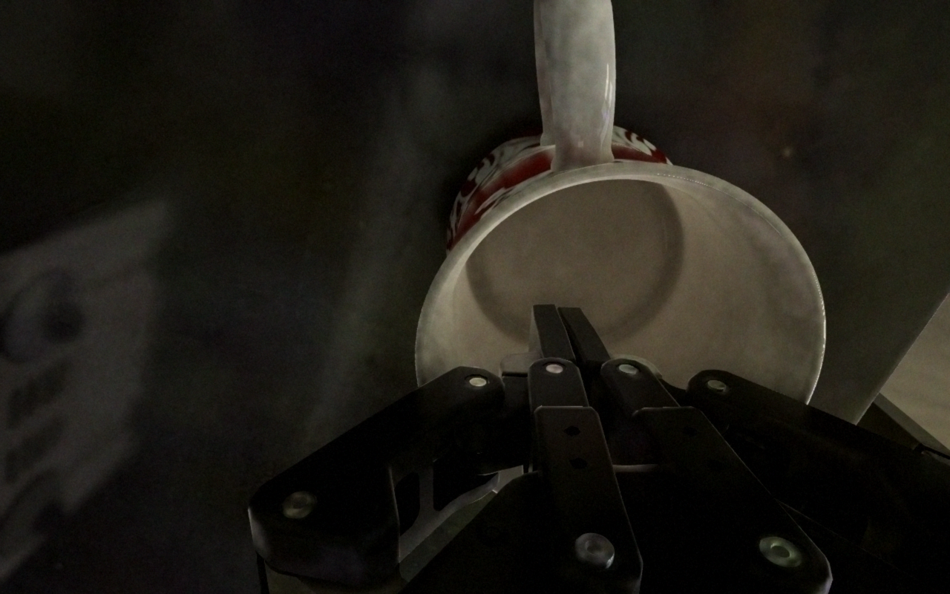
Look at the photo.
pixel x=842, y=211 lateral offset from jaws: right 111 mm
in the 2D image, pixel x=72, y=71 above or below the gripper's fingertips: above
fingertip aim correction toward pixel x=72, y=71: left 164 mm; up 76 mm
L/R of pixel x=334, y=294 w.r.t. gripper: left
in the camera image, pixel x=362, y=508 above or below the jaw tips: below
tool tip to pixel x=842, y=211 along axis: 40 mm
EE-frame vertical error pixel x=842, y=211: up 28 mm
